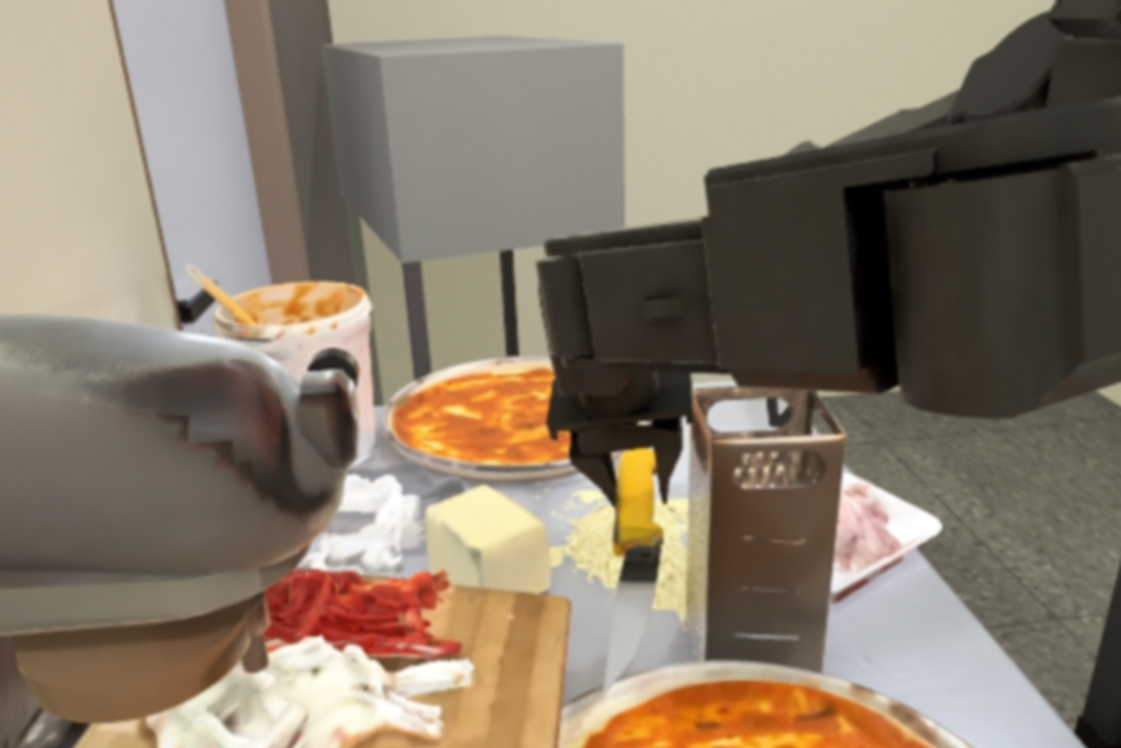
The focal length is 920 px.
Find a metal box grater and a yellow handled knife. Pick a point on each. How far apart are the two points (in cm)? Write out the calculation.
Metal box grater: pixel (762, 581), depth ≈ 69.2 cm
Yellow handled knife: pixel (637, 545), depth ≈ 65.6 cm
Offset across the image ≈ 10.2 cm
Depth offset = 69.2 - 65.6 = 3.6 cm
Straight-line distance = sqrt(offset across the image^2 + depth offset^2) = sqrt(10.2^2 + 3.6^2) = 10.8 cm
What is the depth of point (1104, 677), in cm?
97.3
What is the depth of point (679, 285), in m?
0.46
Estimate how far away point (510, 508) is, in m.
0.84
